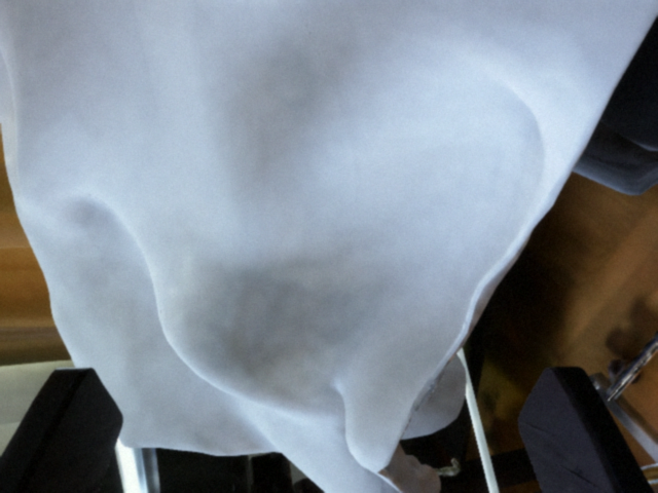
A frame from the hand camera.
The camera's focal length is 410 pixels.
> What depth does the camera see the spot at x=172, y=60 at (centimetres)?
7.2 cm
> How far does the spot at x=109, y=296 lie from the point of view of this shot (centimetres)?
16.2 cm
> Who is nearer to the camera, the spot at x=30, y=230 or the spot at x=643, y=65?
the spot at x=643, y=65
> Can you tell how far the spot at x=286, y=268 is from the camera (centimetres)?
9.6 cm
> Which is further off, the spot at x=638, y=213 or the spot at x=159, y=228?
the spot at x=638, y=213
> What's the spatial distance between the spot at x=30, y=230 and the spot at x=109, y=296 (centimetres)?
3.6 cm
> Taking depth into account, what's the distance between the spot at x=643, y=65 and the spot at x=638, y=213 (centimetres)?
88.2 cm
